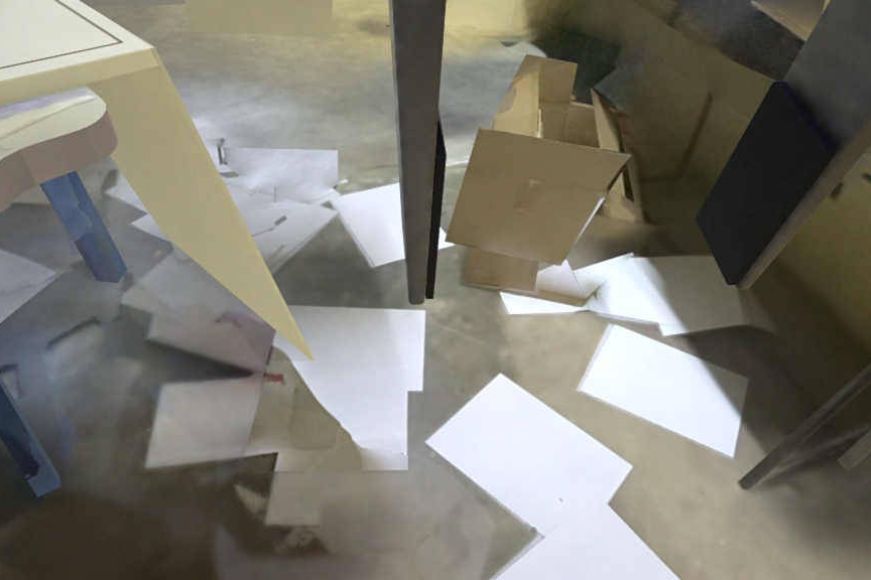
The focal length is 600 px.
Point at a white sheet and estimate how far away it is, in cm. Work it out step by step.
Position in the image: (655, 380)
Edge pixels: (597, 355), (741, 418)
Size in pixels = √((741 − 597)² + (418 − 355)²) = 157 px
Actual size ≈ 35.1 cm
Depth = focal length × actual size / size in pixels = 600 × 35.1 / 157 = 134.1 cm
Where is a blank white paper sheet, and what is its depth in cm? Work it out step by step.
Position in the image: (519, 445)
Edge pixels: (465, 405), (589, 501)
Size in pixels = √((589 − 465)² + (501 − 405)²) = 157 px
Actual size ≈ 32.6 cm
Depth = focal length × actual size / size in pixels = 600 × 32.6 / 157 = 124.6 cm
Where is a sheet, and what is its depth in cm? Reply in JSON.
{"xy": [624, 294], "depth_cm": 163.2}
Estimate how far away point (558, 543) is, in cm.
111.0
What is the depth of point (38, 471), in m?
1.04
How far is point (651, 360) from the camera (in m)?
1.47
